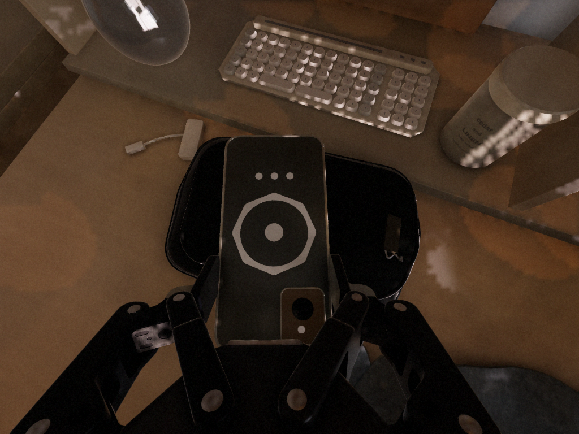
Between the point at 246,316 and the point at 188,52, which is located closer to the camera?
the point at 246,316

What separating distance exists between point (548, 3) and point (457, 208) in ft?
1.039

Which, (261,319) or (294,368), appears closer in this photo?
(294,368)

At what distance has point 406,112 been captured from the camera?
1.040ft

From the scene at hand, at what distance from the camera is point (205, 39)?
0.370m

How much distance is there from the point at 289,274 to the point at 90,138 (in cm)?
35.5

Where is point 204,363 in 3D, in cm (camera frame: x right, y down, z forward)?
(-2.9, 5.0, 8.7)

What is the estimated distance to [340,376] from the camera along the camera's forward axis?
9.1 cm

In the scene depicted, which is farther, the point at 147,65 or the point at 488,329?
the point at 147,65

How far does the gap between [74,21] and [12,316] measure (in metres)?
0.384

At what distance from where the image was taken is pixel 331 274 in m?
0.157

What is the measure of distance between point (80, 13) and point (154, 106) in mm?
161

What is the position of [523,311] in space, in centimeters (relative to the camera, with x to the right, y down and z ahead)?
(24.6, 9.9, 26.7)

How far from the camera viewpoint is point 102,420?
0.078m

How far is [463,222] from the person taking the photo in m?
0.297

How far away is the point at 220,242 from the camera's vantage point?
17.0cm

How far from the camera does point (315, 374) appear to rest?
8.4 centimetres
